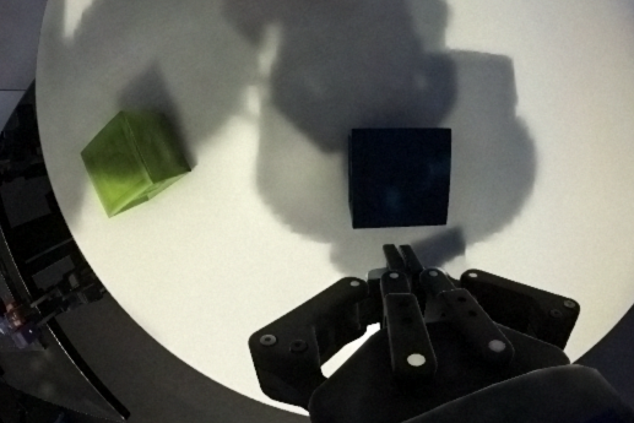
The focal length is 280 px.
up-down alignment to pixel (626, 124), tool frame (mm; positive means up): +106
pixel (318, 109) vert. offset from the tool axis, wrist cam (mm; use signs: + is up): +91
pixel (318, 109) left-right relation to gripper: left
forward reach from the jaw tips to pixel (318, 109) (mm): 43
